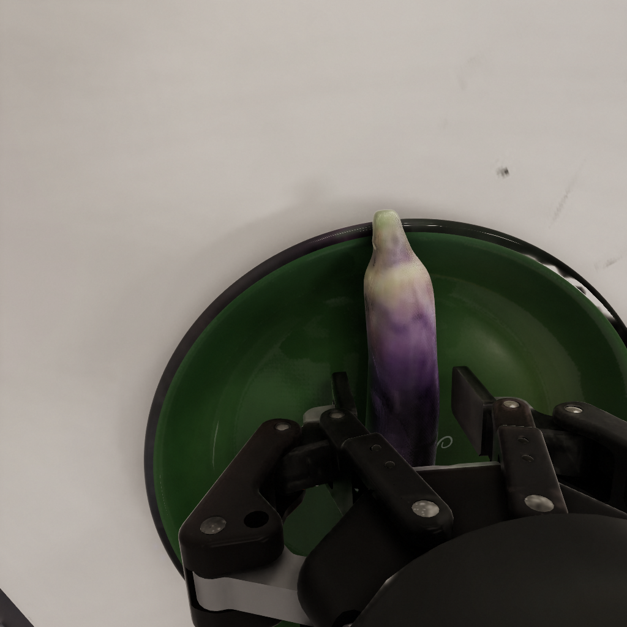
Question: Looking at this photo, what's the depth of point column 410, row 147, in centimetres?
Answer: 20.2 centimetres

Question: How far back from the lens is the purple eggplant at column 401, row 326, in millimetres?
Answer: 171 millimetres

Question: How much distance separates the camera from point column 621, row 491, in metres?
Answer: 0.137 metres

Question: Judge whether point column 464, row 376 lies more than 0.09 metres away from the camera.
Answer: yes

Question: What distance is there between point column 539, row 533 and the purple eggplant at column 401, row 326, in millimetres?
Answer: 104 millimetres

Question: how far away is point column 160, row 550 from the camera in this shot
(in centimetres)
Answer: 25.7 centimetres

